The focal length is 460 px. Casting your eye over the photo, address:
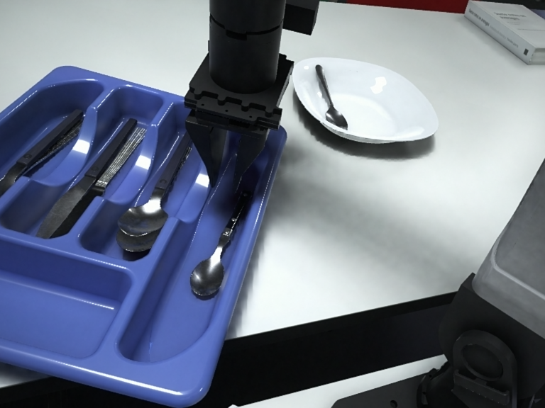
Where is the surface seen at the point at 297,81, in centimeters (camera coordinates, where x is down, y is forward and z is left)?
(-17.6, 65.2, -3.6)

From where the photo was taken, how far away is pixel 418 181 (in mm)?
598

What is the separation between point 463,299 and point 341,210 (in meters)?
0.27

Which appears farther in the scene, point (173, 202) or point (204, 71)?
point (173, 202)

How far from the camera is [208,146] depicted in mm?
398

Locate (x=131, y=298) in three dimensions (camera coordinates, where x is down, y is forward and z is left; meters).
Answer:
(0.071, 0.345, 0.105)

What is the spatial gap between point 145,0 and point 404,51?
19.67 inches

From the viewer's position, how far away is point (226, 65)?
0.36 meters

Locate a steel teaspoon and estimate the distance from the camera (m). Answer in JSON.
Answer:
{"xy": [340, 121], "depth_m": 0.655}

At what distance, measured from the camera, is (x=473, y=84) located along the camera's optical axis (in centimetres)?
85.0

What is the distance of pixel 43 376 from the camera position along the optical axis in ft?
1.12

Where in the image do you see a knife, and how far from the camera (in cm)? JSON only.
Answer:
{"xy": [72, 197], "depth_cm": 45.8}

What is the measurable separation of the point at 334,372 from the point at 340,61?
2.659ft

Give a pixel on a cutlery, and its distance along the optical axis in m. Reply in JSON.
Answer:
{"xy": [3, 188], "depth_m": 0.447}

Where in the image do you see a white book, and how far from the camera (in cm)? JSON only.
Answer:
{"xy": [532, 50], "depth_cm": 95.9}

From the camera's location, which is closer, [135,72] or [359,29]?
[135,72]

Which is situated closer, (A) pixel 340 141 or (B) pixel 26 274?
(B) pixel 26 274

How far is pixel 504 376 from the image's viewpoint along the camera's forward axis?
0.833ft

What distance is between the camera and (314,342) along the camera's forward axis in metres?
1.23

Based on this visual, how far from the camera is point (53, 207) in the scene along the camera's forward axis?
445 millimetres

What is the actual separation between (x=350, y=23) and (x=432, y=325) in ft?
2.95
